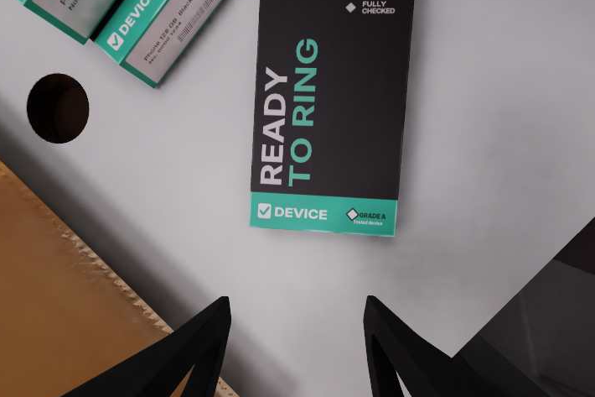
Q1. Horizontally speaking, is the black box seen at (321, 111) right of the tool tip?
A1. yep

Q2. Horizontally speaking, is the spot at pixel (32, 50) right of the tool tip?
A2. nope

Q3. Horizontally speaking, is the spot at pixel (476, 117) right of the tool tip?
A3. yep

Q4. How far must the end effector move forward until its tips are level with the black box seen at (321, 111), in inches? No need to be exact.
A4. approx. 5 inches

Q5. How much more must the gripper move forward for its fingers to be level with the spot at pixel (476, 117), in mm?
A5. approx. 148 millimetres

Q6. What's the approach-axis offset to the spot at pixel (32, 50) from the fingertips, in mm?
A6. approx. 214 millimetres

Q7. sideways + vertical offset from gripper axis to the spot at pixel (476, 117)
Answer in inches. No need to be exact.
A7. right by 5 inches; up by 2 inches

